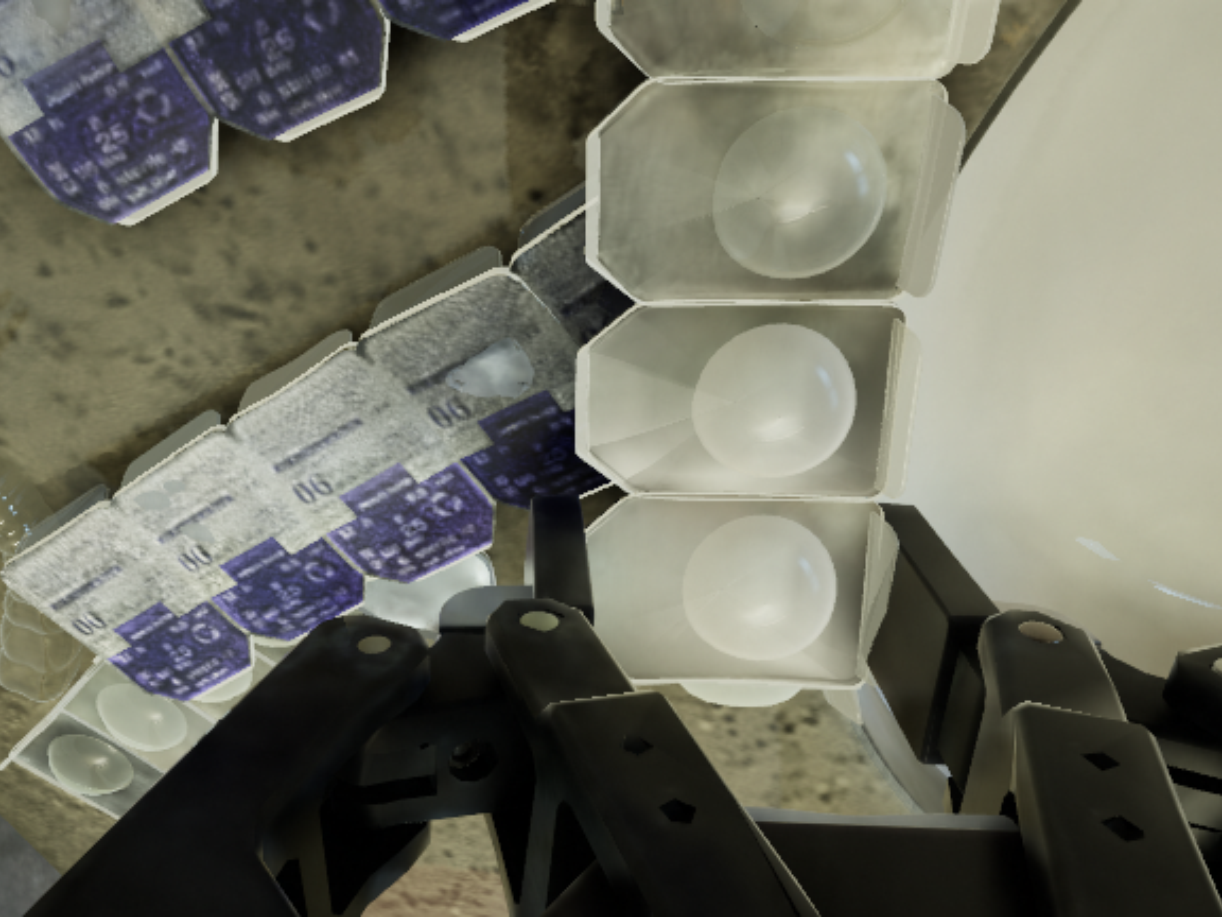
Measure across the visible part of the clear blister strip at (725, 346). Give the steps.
Actual size ≈ 4.4 cm
Edge pixels: (592, 336), (922, 361)
Size in pixels = √((922 - 592)² + (361 - 336)²) = 331 px
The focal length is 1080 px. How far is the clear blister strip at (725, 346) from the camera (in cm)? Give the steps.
Depth = focal length × actual size / size in pixels = 1080 × 4.4 / 331 = 14.4 cm
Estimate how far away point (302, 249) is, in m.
0.168
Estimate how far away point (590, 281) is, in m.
0.154
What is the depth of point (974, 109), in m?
0.137
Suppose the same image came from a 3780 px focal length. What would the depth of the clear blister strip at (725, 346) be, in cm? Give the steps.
Depth = focal length × actual size / size in pixels = 3780 × 4.4 / 331 = 50.2 cm
